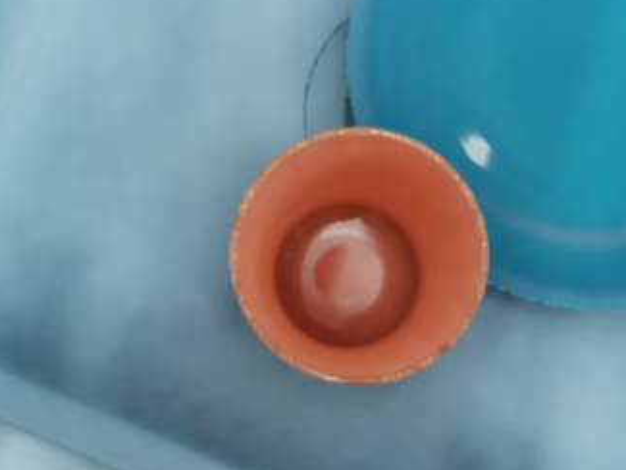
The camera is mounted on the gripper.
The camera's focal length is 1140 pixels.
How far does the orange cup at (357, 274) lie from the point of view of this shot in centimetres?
23.0cm

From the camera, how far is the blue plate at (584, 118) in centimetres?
23.3cm

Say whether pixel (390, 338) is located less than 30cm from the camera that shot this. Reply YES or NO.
YES

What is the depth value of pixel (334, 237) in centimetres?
23.0cm

